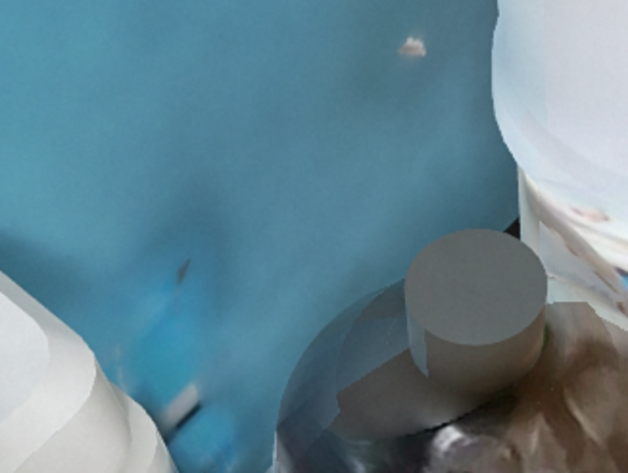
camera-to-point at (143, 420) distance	14.7 in
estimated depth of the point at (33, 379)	12.8 in
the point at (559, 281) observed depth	15.2 in
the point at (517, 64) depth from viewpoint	15.6 in
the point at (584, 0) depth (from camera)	13.2 in
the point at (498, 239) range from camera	13.3 in
